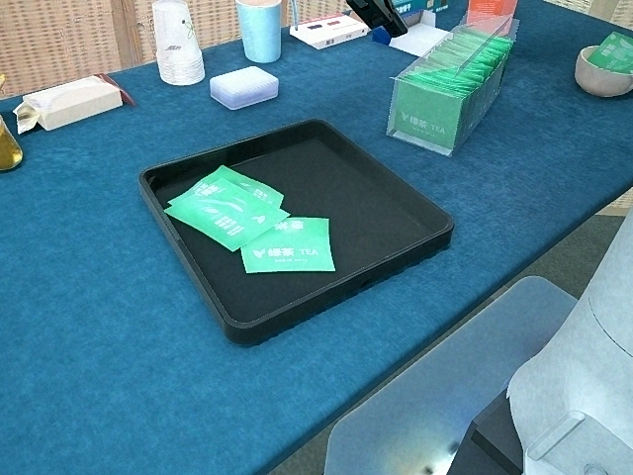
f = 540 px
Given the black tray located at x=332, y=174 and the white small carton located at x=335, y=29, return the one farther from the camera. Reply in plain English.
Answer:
The white small carton, by depth.
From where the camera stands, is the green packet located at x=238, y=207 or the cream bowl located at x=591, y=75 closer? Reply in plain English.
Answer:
The green packet is nearer.
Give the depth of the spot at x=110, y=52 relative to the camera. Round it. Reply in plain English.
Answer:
I'd estimate 147 cm.
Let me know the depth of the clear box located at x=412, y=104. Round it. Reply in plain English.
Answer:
75 cm, roughly.
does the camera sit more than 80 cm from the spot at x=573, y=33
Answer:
Yes.
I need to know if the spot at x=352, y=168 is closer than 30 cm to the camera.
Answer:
No.
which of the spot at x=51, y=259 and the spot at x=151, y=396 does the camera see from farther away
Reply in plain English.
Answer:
The spot at x=51, y=259 is further away.
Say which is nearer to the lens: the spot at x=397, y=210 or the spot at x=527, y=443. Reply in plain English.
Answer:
Going with the spot at x=527, y=443.
